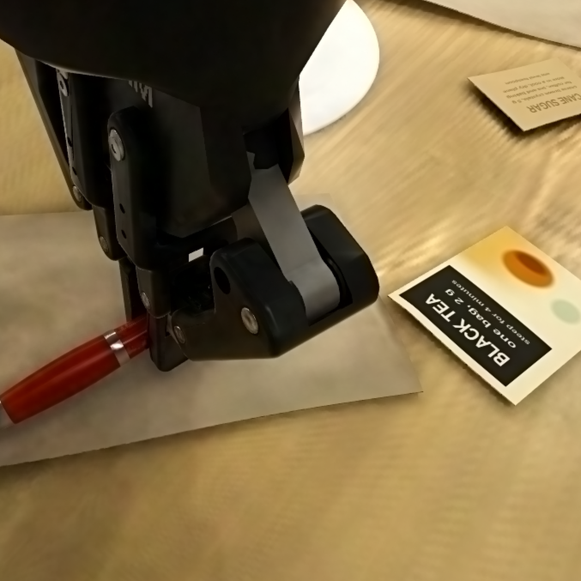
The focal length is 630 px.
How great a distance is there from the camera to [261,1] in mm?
92

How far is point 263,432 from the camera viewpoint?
20.9 centimetres

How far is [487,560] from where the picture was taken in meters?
0.196

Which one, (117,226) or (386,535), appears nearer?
(117,226)

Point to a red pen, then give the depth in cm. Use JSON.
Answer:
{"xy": [50, 387], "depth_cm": 19.1}

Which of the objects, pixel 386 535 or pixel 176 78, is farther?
pixel 386 535

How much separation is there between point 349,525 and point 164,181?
12.2cm

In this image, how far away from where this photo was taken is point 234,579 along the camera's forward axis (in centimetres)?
18.2

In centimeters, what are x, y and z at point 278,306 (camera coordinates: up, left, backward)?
(-0.3, 0.2, -11.6)

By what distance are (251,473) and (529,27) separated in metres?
0.310

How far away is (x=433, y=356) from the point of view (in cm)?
23.6

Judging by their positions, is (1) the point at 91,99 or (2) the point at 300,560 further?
(2) the point at 300,560

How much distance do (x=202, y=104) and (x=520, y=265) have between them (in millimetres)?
190

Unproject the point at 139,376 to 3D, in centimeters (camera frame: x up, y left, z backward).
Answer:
(-2.9, 5.1, -21.1)

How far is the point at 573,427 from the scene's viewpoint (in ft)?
0.743

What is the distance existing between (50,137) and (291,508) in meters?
0.134

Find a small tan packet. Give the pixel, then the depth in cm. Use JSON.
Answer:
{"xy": [547, 83], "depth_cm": 33.8}

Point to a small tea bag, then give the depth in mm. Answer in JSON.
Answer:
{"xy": [544, 306], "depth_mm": 250}

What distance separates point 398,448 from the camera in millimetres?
213

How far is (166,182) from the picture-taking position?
5.13 inches
